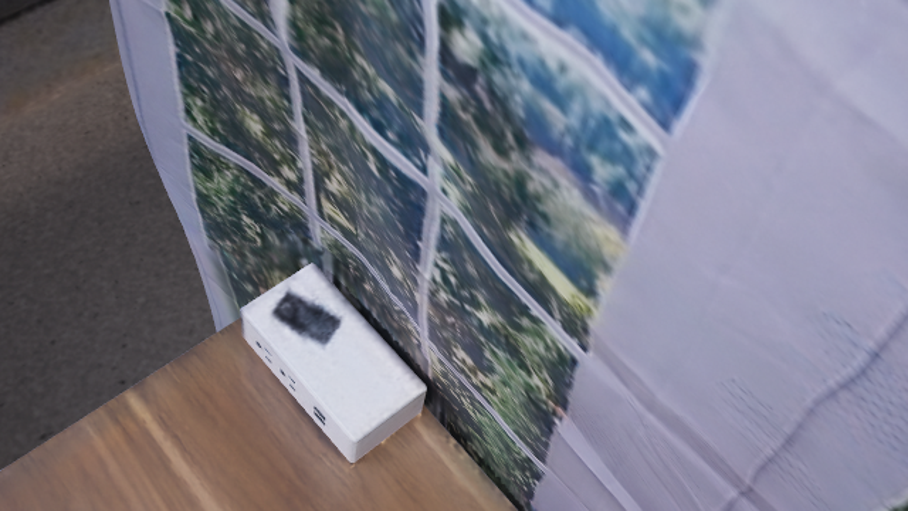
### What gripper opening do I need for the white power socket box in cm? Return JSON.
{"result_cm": 7.9}

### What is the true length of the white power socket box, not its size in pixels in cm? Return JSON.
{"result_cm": 14.6}

